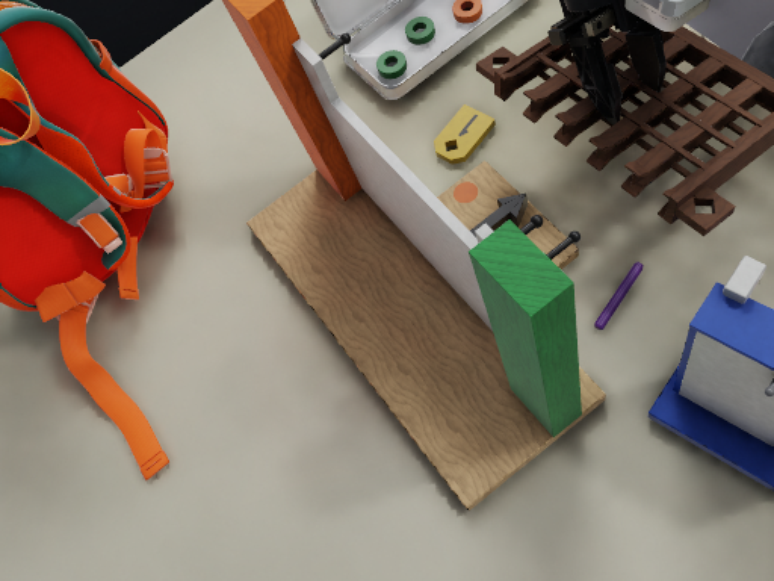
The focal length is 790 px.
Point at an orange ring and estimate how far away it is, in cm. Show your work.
Pixel: (458, 9)
Opposite edges: (453, 12), (482, 12)
Size in the image = 482 − 453 = 29 px
Physical size ≈ 2.9 cm
Depth = focal length × physical size ÷ size in the image = 790 × 2.9 ÷ 29 = 79.0 cm
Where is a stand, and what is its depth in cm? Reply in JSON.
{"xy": [416, 297], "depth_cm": 67.1}
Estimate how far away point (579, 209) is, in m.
0.686
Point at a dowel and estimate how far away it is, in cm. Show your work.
Pixel: (609, 304)
Opposite edges: (597, 329), (640, 263)
Size in the image = √((640 − 597)² + (329 − 263)²) = 79 px
Physical size ≈ 6.7 cm
Depth = focal length × physical size ÷ size in the image = 790 × 6.7 ÷ 79 = 67.0 cm
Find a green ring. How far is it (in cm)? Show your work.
Pixel: (416, 37)
Opposite edges: (405, 31), (434, 31)
Size in the image = 434 − 405 = 29 px
Physical size ≈ 3.0 cm
Depth = focal length × physical size ÷ size in the image = 790 × 3.0 ÷ 29 = 81.7 cm
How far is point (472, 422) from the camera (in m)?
0.614
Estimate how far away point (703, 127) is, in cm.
57.9
